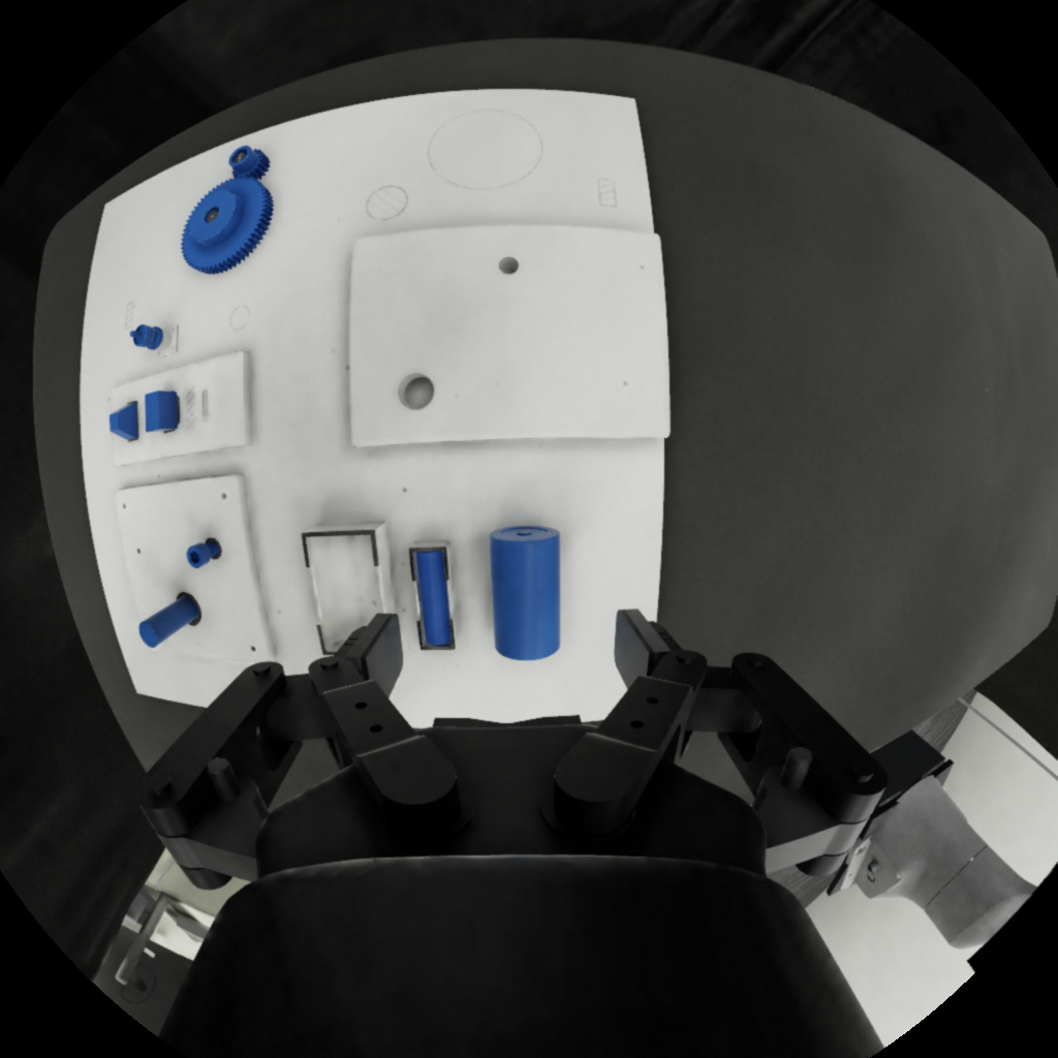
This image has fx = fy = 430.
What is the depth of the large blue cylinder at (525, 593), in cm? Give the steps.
True span ≈ 6.3 cm
Endpoints: (523, 526), (528, 660)
Span in the image = √((528 − 523)² + (660 − 526)²) = 134 px
Distance = focal length × true span ÷ span in the image = 430 × 6.3 ÷ 134 = 20.2 cm
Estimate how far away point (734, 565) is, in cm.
23.6
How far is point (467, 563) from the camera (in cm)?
21.8
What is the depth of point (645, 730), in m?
0.07
